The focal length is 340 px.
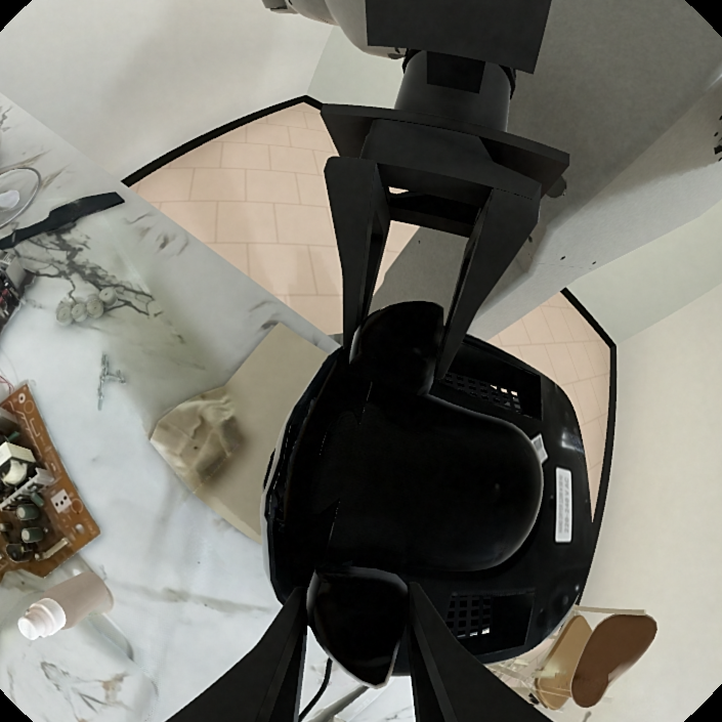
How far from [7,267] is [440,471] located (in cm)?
43.8

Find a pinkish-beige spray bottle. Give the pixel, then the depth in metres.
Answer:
[89, 596], 0.148 metres

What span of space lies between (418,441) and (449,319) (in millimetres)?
58

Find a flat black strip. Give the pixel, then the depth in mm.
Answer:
[88, 208], 301 mm

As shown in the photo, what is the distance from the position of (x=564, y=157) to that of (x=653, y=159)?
8.19 inches

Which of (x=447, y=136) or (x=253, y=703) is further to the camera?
(x=447, y=136)

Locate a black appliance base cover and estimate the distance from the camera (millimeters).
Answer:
(470, 470), 128 millimeters

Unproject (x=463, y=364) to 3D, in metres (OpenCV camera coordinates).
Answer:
(0.057, 0.002, 0.181)

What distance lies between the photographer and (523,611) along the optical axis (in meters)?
0.119

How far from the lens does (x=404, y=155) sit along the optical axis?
0.355 feet

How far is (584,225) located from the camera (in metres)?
0.264

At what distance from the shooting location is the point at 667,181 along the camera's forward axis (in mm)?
205

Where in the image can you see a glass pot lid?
[29, 179]

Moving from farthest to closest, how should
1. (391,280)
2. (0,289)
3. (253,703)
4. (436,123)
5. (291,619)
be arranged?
(391,280) → (0,289) → (436,123) → (291,619) → (253,703)

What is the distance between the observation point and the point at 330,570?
0.296 feet

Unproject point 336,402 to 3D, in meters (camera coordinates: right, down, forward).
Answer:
(-0.009, 0.015, 0.120)

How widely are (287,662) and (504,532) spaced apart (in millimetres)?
101

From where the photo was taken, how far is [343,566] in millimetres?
101

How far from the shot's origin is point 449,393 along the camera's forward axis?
150 millimetres

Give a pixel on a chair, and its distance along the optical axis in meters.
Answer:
(598, 652), 0.659 meters

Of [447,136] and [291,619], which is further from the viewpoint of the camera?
[447,136]

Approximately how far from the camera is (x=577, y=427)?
182 millimetres

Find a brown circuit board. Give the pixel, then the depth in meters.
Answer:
(27, 470), 0.181 meters
